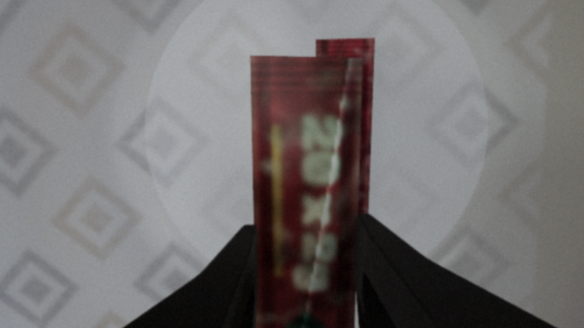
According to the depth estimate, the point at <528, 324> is 6.9cm from the camera.
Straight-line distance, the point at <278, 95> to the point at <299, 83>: 0.5cm.
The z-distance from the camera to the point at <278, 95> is 11.8cm.
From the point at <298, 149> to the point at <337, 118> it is 1.1cm.
